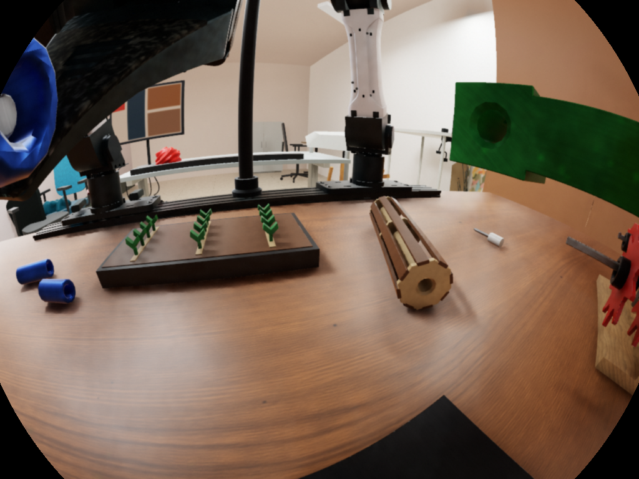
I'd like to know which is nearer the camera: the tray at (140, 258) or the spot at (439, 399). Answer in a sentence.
Comparing how far the tray at (140, 258) and the spot at (439, 399) are from the camera, the nearer is the spot at (439, 399).
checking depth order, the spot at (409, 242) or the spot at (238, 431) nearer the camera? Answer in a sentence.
Between the spot at (409, 242) and the spot at (238, 431), the one more in the foreground is the spot at (238, 431).
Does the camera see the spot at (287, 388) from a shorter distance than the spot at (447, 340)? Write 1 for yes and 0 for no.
1
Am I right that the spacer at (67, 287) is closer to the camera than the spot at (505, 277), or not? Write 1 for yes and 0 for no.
1
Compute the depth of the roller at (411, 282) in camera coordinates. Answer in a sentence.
The estimated depth of the roller at (411, 282) from the camera is 0.156 m.
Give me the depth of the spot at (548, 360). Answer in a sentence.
The distance from the camera to the spot at (548, 360) is 0.101 m.
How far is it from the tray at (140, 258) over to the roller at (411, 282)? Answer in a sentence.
The straight-line distance between the tray at (140, 258) and the roller at (411, 282) is 0.226 m.
